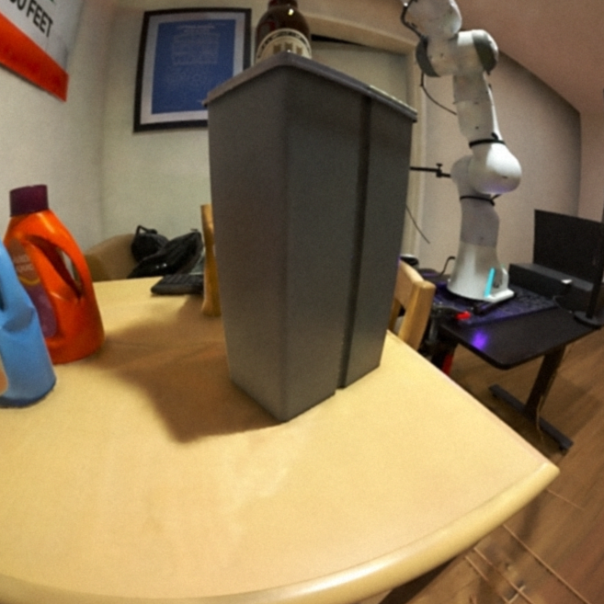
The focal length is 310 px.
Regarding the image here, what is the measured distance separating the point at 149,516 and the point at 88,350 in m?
0.322

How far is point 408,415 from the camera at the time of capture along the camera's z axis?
332 mm

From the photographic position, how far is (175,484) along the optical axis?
22.7 centimetres

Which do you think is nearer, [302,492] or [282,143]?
[282,143]

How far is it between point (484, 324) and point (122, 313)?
32.93 inches

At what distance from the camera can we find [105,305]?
62.8 cm

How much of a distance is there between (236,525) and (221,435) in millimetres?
112

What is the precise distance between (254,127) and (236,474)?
12.16 inches

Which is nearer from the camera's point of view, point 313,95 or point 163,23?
point 313,95

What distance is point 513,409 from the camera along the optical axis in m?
1.363

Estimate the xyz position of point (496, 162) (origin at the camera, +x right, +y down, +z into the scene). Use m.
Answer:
(0.455, -0.321, 0.563)

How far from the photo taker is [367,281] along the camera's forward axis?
34.2 centimetres

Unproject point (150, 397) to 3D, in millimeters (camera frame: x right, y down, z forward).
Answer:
(-190, 122, 342)

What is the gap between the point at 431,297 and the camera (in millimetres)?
515

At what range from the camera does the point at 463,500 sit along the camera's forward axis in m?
0.209

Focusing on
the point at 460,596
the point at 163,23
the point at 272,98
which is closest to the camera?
the point at 272,98

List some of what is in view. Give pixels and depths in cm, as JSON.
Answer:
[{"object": "dark grey bin", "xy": [270, 127], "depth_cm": 21.5}, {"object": "black keyboard", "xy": [170, 286], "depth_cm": 70.8}]

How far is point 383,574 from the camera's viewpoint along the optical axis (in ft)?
0.511
